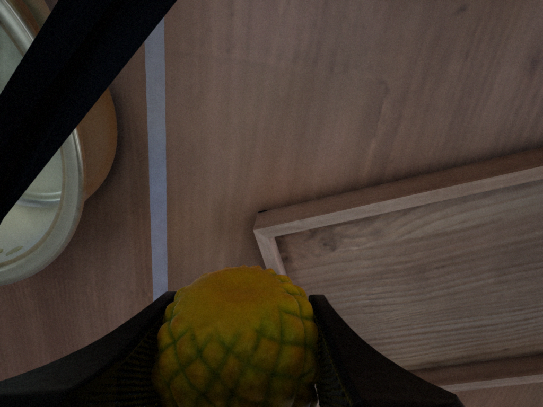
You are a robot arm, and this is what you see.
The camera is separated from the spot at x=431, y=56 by 17 cm.
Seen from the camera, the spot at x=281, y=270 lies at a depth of 21 cm.
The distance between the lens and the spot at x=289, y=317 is 10 cm.
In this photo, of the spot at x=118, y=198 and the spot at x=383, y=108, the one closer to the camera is the spot at x=383, y=108.
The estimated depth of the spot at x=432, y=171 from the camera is 20 cm.
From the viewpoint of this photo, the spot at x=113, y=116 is 19 cm away.
